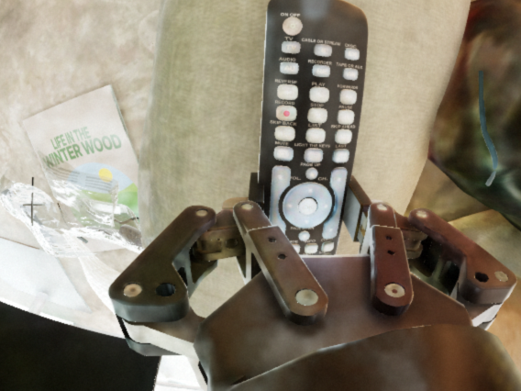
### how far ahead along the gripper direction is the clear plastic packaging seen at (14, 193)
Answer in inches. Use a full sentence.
The axial distance from the jaws to the clear plastic packaging seen at (14, 193) is 4.1 in.

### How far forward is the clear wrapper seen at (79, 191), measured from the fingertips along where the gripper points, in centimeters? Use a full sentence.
Along the tool axis, the clear wrapper seen at (79, 191) sits beyond the tool tip by 12.7 cm.

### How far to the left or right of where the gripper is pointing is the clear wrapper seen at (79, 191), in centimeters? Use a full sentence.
In the left-right direction, the clear wrapper seen at (79, 191) is displaced from the claw by 23.7 cm to the left.

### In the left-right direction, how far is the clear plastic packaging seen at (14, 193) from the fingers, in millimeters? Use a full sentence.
The sideways correction needed to align the end effector with the clear plastic packaging seen at (14, 193) is 331 mm to the left.

